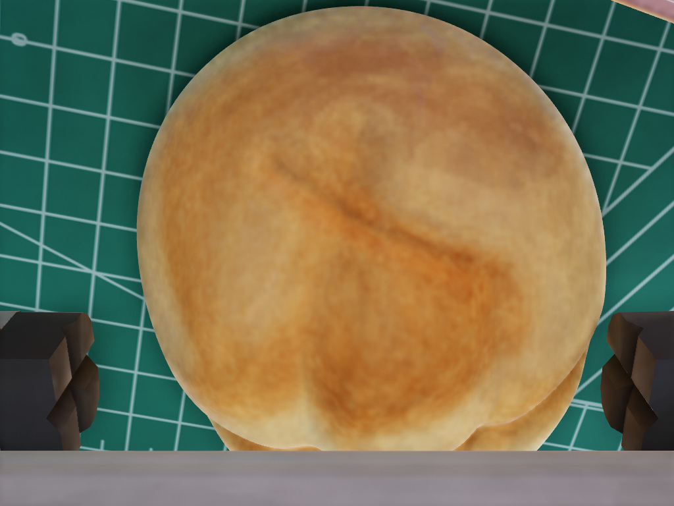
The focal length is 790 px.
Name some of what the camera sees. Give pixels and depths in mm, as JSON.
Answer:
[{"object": "round bun", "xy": [405, 193], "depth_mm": 99}]

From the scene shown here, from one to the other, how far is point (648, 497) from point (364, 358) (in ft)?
0.149

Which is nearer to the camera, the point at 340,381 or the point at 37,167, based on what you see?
the point at 340,381

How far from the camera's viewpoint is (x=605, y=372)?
11.9cm

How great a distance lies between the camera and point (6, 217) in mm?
144

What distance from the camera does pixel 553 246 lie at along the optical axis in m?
0.106

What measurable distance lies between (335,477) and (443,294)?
1.63 inches

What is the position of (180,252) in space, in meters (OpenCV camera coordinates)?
(-0.021, 0.000, 0.107)

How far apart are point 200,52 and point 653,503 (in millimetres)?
102

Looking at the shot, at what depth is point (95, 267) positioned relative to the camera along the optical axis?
14.8 cm

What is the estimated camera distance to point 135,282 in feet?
0.488

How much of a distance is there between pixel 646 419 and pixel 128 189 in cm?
9.3

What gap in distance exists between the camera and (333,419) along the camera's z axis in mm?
107

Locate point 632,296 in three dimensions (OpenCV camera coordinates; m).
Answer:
(0.056, 0.008, 0.150)

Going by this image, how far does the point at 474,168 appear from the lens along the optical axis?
10.0cm

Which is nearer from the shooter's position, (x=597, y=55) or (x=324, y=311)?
(x=324, y=311)

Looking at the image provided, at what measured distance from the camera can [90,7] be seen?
5.12 inches
